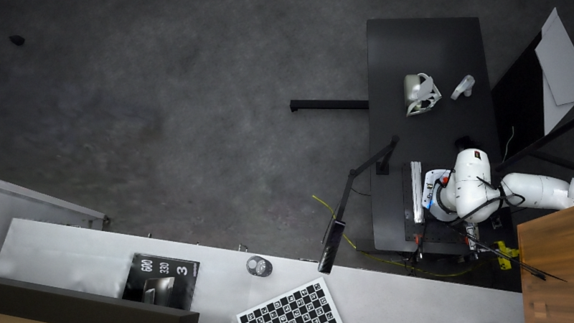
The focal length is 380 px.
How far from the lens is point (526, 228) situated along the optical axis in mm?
1102

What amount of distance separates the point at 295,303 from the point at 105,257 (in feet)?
2.913

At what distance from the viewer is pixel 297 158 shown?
2.730 m

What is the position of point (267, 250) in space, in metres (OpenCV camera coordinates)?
(-0.131, 0.581, 2.552)

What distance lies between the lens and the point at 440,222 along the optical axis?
1.667 m

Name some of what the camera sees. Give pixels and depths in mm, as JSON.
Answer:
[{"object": "white panel", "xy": [565, 75], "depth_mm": 1940}, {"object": "headset", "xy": [416, 92], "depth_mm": 1794}, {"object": "plastic water bottle", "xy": [265, 267], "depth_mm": 1460}]

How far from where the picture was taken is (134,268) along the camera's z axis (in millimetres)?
1726

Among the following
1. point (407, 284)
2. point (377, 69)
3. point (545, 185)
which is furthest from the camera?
point (377, 69)

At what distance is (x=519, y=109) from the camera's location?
7.175 ft

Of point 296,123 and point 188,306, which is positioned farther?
point 296,123

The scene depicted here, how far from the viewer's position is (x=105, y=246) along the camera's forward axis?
1773 millimetres

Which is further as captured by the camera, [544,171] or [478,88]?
[544,171]

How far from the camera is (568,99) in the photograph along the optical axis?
74.74 inches

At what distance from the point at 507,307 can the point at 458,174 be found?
24.87 inches

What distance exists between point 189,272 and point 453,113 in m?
1.421

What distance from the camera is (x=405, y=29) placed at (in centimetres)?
200.1

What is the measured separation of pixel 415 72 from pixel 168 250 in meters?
1.458

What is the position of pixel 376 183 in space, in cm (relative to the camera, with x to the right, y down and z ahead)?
(40.6, 9.8, 176.0)
